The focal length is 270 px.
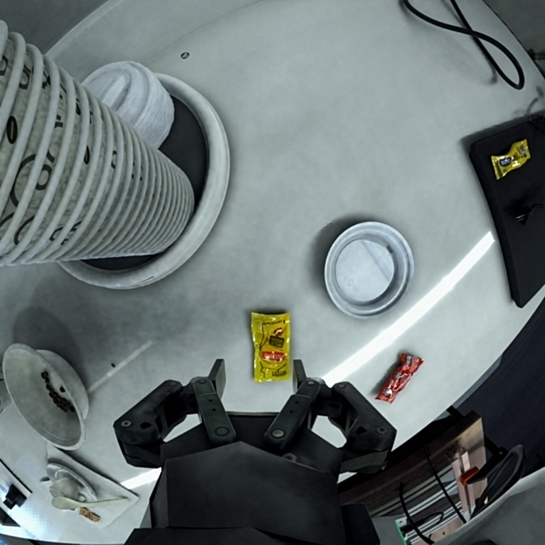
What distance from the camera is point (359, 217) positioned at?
0.251 metres

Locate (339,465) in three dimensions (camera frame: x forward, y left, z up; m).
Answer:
(0.090, -0.029, -0.082)

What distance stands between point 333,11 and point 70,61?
1.023ft

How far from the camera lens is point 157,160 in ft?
0.473

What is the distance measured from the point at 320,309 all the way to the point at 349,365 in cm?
7.4

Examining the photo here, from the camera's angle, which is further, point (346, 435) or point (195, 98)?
point (195, 98)

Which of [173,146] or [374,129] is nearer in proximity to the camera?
[173,146]

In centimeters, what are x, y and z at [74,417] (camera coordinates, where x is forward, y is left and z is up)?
(26.5, 28.1, -20.5)

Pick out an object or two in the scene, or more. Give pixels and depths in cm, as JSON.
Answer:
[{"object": "cream spoon", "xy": [97, 503], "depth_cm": 25.4}, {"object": "yellow sauce packet", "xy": [503, 165], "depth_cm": 22.3}, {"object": "black cable", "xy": [447, 27], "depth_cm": 18.5}, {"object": "small yellow packet", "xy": [272, 352], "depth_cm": 25.6}, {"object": "white bowl", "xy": [24, 369], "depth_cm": 23.8}, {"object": "white lid", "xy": [370, 287], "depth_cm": 25.6}]

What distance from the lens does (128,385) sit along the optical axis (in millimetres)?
267

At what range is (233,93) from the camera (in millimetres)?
233

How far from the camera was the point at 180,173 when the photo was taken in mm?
199

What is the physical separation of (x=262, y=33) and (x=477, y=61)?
1.075ft

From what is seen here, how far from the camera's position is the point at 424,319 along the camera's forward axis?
26.5cm

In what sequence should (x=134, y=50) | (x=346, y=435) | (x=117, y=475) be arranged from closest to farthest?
(x=346, y=435)
(x=134, y=50)
(x=117, y=475)

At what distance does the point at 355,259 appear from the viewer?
0.830 ft

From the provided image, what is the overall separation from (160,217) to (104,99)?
122mm

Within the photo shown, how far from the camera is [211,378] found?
0.166 metres
